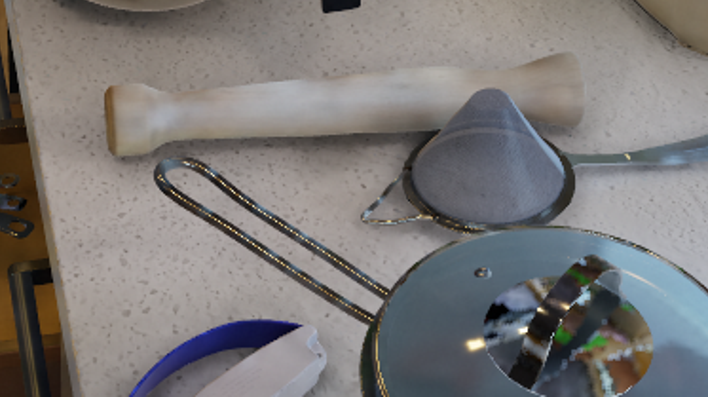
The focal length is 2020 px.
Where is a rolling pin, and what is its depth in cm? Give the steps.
Pixel: (558, 94)
Opposite edges: (104, 119), (586, 88)
Span in pixels = √((586 - 104)² + (119 - 88)²) = 483 px
Actual span ≈ 27.7 cm
Distance from the camera = focal length · actual span / span in pixels = 2020 · 27.7 / 483 = 115.8 cm
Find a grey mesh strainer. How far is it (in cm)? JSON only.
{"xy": [490, 171], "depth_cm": 110.6}
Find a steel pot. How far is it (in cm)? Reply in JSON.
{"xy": [361, 314], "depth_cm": 92.5}
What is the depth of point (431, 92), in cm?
116.4
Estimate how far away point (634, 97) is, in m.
1.240
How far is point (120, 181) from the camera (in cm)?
112.6
